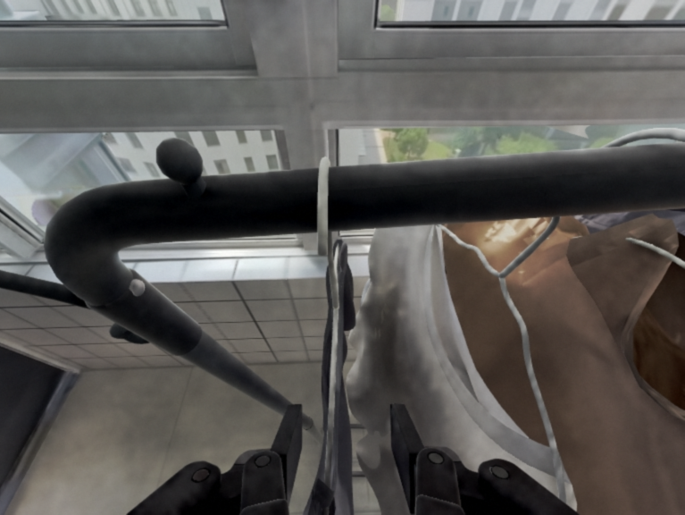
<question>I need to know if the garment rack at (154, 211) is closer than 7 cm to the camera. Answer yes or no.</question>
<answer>No</answer>
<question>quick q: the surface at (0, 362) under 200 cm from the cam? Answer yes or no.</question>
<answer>Yes</answer>
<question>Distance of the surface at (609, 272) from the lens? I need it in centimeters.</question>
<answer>~20.8 cm</answer>
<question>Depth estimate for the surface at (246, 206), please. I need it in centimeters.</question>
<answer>~8.8 cm</answer>
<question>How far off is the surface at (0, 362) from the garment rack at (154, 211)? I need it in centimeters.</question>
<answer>~155.1 cm</answer>
